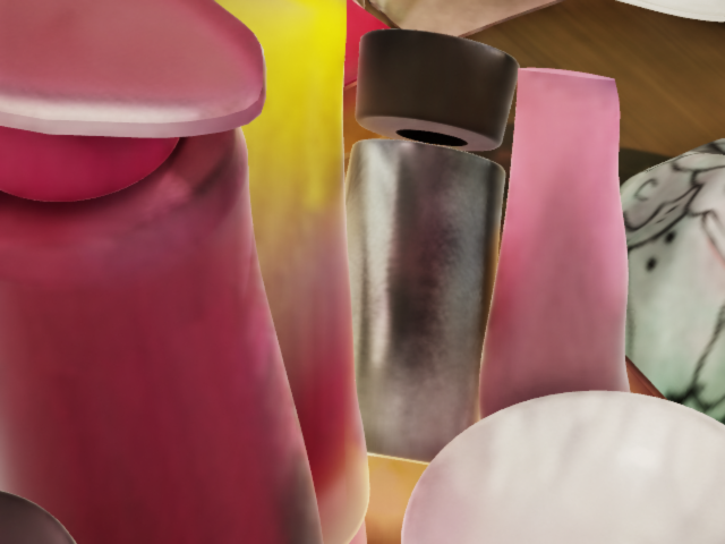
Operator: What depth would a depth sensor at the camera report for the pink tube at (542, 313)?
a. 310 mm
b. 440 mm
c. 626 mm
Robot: b.
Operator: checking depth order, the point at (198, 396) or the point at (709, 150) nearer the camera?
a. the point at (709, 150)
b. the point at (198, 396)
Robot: b.
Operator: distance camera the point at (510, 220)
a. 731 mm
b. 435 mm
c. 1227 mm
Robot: b.
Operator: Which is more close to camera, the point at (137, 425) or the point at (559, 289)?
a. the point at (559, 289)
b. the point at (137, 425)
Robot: b.
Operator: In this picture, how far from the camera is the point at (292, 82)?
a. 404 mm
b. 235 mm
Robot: a.
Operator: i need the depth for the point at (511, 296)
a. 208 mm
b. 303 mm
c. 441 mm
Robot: c.
